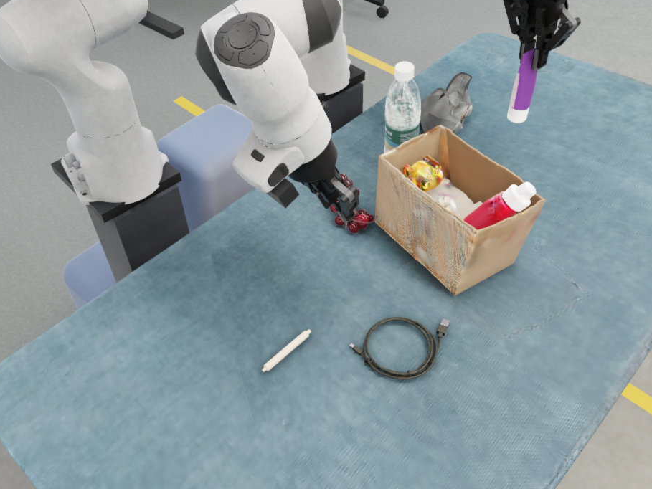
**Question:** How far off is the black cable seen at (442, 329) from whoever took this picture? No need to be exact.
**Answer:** The black cable seen at (442, 329) has a depth from the camera of 101 centimetres.

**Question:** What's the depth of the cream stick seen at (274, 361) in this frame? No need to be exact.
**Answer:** The z-distance from the camera to the cream stick seen at (274, 361) is 97 centimetres.

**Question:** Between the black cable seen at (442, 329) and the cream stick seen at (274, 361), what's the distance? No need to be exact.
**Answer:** The black cable seen at (442, 329) and the cream stick seen at (274, 361) sit about 26 centimetres from each other.

